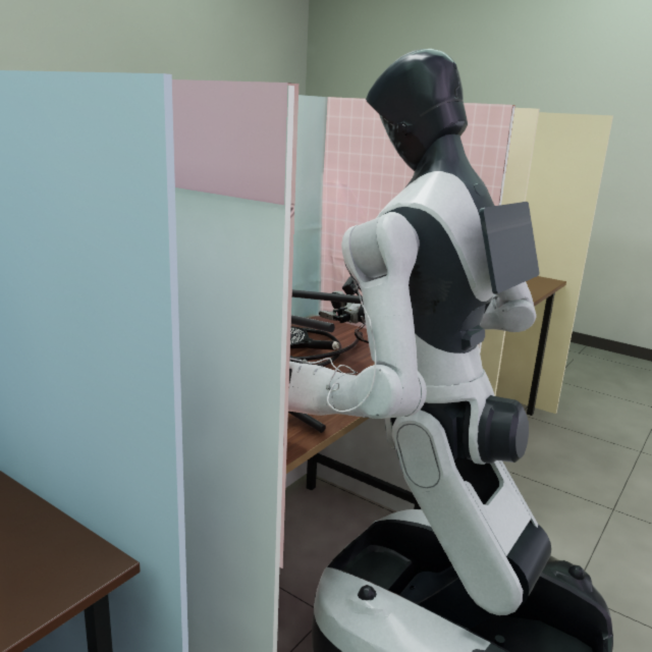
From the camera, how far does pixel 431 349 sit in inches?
54.67

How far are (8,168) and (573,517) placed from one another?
2.349 meters

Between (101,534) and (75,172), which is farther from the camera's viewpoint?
(101,534)

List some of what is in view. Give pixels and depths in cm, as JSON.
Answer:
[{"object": "stool", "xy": [297, 294], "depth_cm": 177.6}]

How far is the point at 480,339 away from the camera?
144.0 cm

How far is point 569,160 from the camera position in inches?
119.72

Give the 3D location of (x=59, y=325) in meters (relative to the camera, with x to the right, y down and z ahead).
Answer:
(-0.480, -0.001, 1.127)

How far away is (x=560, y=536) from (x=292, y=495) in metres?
1.054

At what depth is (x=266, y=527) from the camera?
4.383 ft

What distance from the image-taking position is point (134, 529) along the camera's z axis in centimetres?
114.5

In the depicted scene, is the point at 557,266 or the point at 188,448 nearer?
the point at 188,448

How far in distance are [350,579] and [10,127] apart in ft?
4.270

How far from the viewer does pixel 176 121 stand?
119.6 cm

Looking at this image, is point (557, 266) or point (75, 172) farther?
point (557, 266)

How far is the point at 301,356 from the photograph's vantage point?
6.662ft

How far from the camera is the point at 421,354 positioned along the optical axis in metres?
1.398

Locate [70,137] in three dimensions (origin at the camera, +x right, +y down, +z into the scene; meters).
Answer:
(-0.398, -0.294, 0.974)

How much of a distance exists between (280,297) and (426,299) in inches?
13.91
